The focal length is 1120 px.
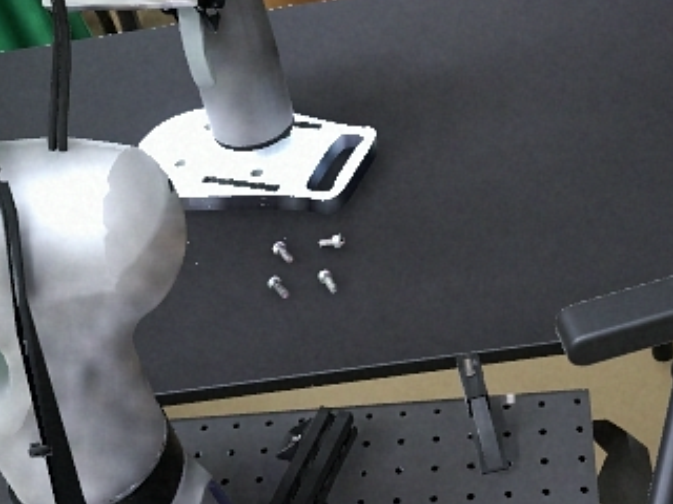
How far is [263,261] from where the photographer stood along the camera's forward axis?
3.835 feet

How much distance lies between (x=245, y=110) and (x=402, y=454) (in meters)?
0.445

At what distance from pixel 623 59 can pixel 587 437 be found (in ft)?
1.847

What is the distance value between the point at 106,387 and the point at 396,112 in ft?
2.308

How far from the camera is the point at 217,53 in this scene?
1.168m

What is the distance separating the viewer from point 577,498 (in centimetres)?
87.2

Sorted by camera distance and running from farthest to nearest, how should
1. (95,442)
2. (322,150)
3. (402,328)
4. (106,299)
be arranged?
(322,150), (402,328), (95,442), (106,299)

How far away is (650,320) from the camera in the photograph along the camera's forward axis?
2.315 feet

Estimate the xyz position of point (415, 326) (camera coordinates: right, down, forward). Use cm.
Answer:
(7.5, 7.0, 105.5)

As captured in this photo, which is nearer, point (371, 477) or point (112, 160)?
point (112, 160)

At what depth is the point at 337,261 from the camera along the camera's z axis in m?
1.146

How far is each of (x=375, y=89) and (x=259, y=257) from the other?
30.5 centimetres

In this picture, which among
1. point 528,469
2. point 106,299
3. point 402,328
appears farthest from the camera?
point 402,328

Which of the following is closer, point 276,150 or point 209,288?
point 209,288

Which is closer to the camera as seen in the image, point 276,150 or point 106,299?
point 106,299

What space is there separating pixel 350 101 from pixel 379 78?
0.178ft

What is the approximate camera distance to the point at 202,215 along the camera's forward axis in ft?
4.093

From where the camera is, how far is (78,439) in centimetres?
70.6

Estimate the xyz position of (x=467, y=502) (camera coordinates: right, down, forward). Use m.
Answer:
(0.105, 0.201, 0.892)

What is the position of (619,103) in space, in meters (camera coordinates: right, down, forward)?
(0.318, -0.167, 1.245)

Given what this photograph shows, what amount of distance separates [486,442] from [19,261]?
458 mm

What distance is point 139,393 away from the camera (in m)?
0.739

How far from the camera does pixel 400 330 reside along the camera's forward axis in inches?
41.52
